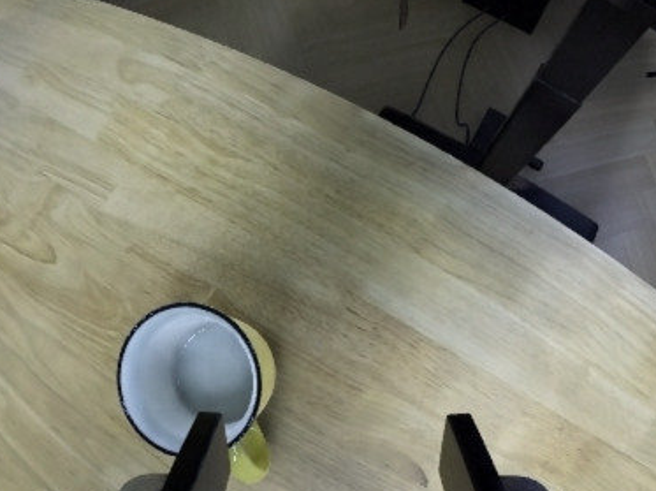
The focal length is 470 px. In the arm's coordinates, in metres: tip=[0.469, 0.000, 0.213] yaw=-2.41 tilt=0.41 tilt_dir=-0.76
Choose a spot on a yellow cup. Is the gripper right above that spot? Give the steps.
Yellow cup: at (157, 352)
Going straight down, the gripper lands at: (349, 372)
Gap right in the image ≈ -0.135 m
Gap up in the image ≈ 0.015 m
Image right, in the arm's axes = (cos(yaw), sin(yaw)) = (cos(-2.41), sin(-2.41)) = (-0.744, -0.668)
Image up, in the arm's axes = (-sin(yaw), cos(yaw)) = (0.668, -0.744)
Move = gap right × image right + gap up × image up = -0.135 × (-0.744, -0.668) + 0.015 × (0.668, -0.744) = (0.110, 0.079) m
Target = tip + move = (0.469, 0.000) + (0.110, 0.079) = (0.579, 0.079) m
Length of the move = √(0.110² + 0.079²) = 0.135 m
Lined up (within 0.02 m)? 0.135 ≥ 0.02, so no
